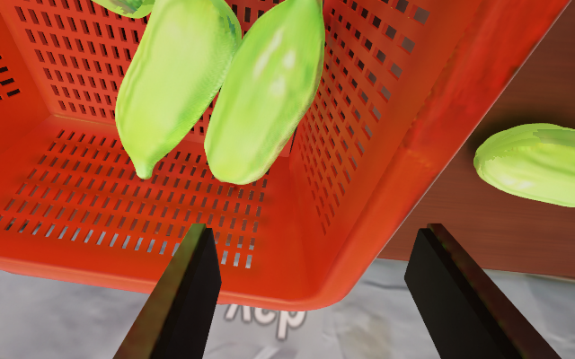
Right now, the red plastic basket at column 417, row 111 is 52 millimeters from the gripper tips.
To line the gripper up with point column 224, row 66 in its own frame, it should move 41 millimeters left and 47 millimeters up.
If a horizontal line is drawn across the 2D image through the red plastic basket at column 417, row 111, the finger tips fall below it.
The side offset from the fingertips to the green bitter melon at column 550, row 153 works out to 146 millimeters right.
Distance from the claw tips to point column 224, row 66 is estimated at 102 millimeters.
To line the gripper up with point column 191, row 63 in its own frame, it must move 50 millimeters up.
